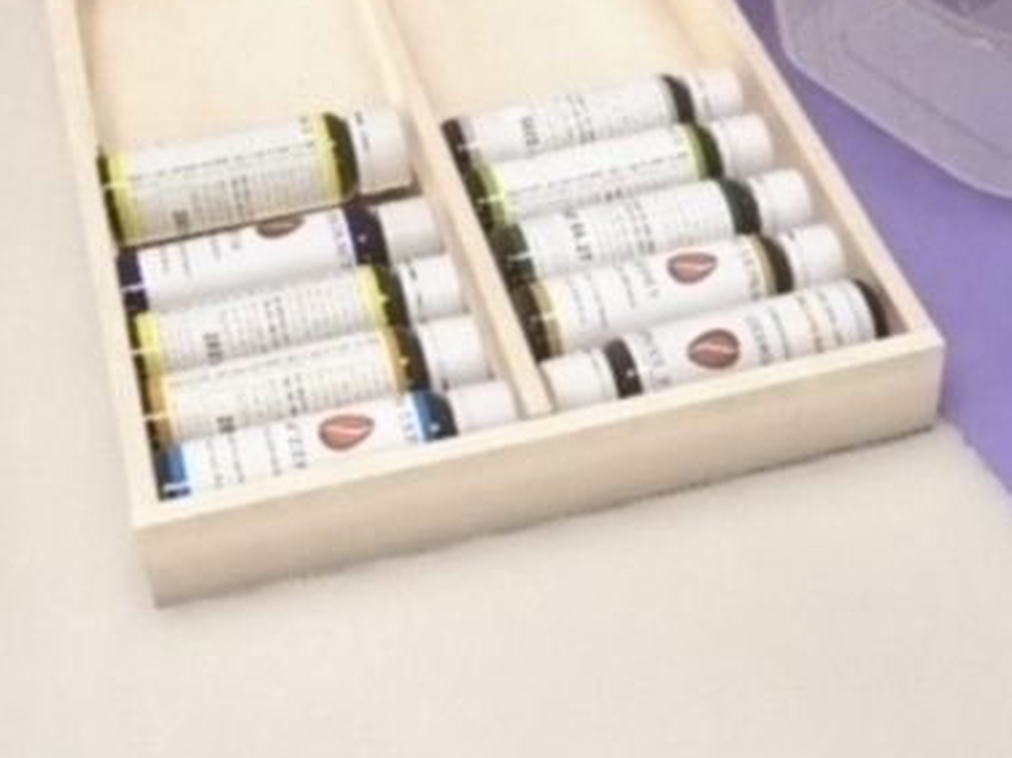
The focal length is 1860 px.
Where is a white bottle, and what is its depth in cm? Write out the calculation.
Location: (308, 149)
Edge pixels: (220, 132), (238, 223)
Size in pixels = √((238 - 220)² + (223 - 132)²) = 93 px
Real size ≈ 2.3 cm
Distance = focal length × real size / size in pixels = 1860 × 2.3 / 93 = 46.0 cm
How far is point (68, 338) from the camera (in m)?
0.459
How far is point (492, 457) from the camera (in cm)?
39.2
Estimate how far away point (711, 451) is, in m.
0.411
